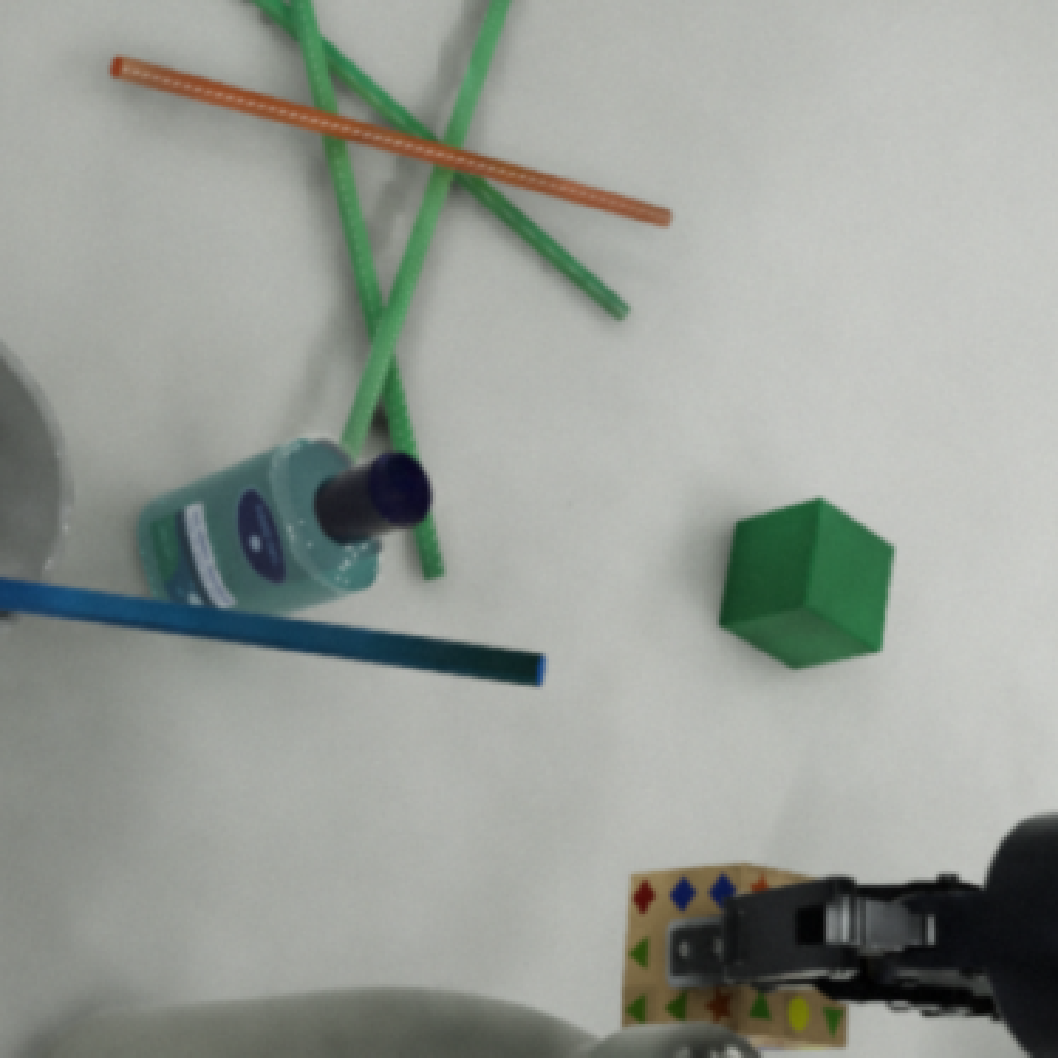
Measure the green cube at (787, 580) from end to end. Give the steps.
Physical size ≈ 6.8 cm
Edges: (727, 572), (888, 595)
Size in pixels = √((888 - 727)² + (595 - 572)²) = 163 px
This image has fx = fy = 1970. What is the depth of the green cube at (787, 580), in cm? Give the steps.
Distance from the camera = focal length · physical size / size in pixels = 1970 · 6.8 / 163 = 82.2 cm
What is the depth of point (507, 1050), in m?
0.439
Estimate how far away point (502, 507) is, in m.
0.746
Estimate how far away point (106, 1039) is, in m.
0.541
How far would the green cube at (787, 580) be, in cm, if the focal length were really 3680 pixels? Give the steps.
Distance from the camera = focal length · physical size / size in pixels = 3680 · 6.8 / 163 = 153.5 cm
